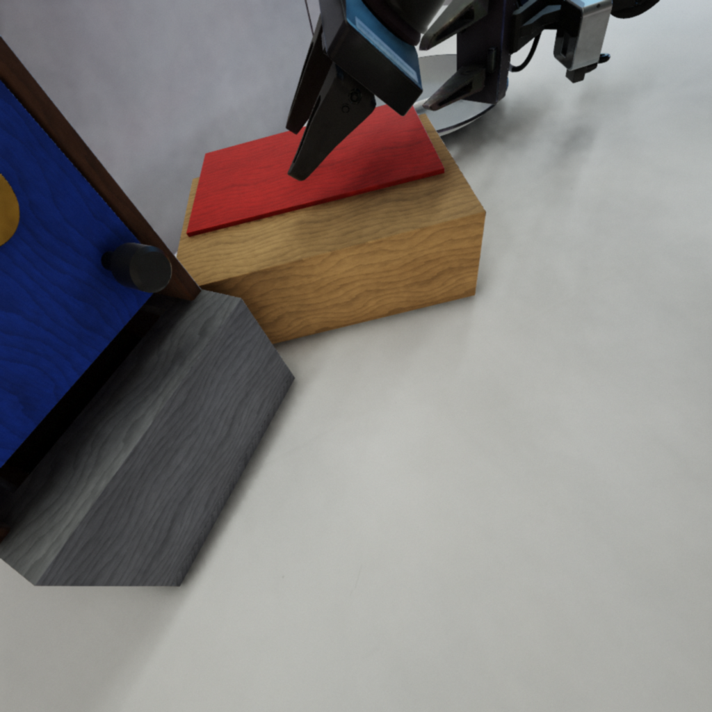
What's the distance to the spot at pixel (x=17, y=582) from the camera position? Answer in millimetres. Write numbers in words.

Two hundred thirty-six millimetres

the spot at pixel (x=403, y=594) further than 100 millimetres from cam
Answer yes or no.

Yes

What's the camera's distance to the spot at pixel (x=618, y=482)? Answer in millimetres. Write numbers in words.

Two hundred two millimetres

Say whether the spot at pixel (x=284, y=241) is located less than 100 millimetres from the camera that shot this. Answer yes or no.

No

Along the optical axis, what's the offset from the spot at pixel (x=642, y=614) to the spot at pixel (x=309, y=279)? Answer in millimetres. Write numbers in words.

Eighty-one millimetres

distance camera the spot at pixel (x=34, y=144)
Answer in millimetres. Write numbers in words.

One hundred thirty millimetres

